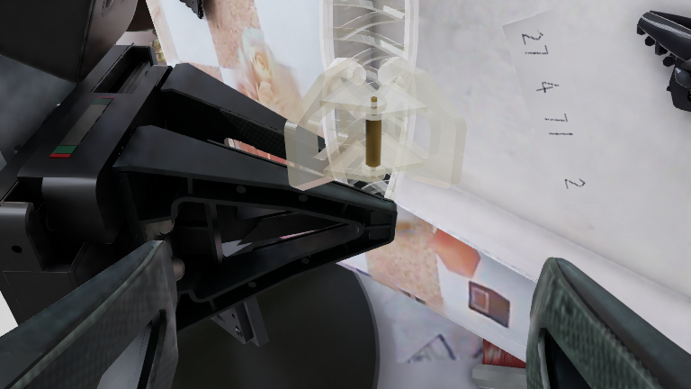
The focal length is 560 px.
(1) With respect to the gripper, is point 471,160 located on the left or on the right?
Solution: right
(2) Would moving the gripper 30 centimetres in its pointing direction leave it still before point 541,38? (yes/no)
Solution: no
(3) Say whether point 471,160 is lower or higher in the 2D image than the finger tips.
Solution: higher
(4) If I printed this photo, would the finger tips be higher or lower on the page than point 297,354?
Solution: higher
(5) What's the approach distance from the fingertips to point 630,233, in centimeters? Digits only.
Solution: 9.8
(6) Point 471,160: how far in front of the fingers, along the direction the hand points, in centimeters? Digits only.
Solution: 14.9
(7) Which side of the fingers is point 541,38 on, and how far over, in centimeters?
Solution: 6.9 right
